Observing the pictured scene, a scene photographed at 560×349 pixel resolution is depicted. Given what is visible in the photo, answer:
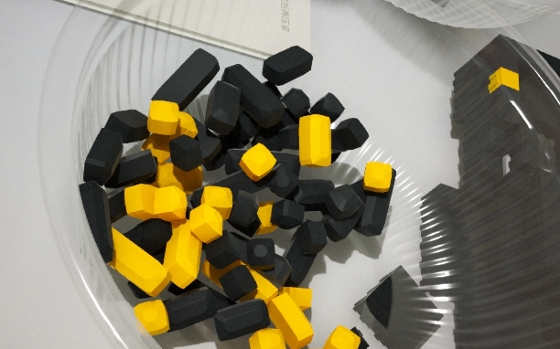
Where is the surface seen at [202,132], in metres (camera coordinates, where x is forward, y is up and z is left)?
(0.335, 0.012, 0.022)

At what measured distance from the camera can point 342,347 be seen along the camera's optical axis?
320 mm

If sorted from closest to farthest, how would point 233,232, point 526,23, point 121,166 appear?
1. point 121,166
2. point 233,232
3. point 526,23

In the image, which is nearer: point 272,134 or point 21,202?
point 21,202

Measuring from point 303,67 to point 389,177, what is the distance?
0.042 metres

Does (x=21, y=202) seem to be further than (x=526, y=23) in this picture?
No

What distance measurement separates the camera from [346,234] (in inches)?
13.42

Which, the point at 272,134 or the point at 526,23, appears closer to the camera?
the point at 272,134

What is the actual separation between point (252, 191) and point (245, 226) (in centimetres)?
1.4

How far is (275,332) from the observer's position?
1.029ft

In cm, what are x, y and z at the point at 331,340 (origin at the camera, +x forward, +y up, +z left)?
(32.1, -4.6, -1.4)

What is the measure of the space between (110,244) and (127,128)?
36mm

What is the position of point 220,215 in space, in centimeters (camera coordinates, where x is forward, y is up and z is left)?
(32.2, -1.1, 1.6)

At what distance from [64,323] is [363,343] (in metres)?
0.085

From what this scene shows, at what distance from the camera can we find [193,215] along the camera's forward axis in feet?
1.024

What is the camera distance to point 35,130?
1.076 ft

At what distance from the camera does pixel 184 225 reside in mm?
314

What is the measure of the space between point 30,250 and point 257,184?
0.216 feet

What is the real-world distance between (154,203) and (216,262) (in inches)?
0.90

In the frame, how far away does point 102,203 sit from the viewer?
29.7 cm

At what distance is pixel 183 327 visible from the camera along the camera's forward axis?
0.308 meters

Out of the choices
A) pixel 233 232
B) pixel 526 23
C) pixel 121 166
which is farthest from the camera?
pixel 526 23

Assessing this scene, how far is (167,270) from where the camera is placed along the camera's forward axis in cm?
29.6
